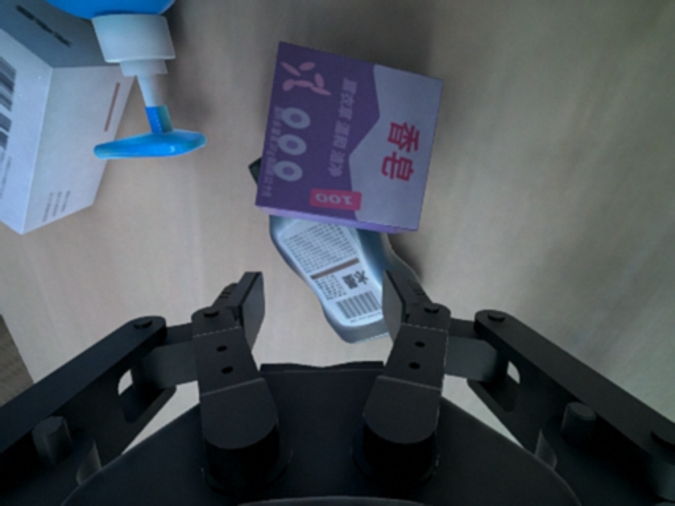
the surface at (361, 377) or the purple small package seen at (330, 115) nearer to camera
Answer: The surface at (361, 377) is in front.
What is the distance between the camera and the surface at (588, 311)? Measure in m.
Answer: Estimated at 0.215 meters.
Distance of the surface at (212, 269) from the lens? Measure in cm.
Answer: Approximately 27.9 centimeters.
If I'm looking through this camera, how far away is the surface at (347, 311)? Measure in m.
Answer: Maybe 0.216 meters.
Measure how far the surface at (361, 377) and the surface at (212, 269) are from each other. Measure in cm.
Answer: Somewhere around 22.5 centimeters.
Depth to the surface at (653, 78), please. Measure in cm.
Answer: Approximately 15.5 centimeters.
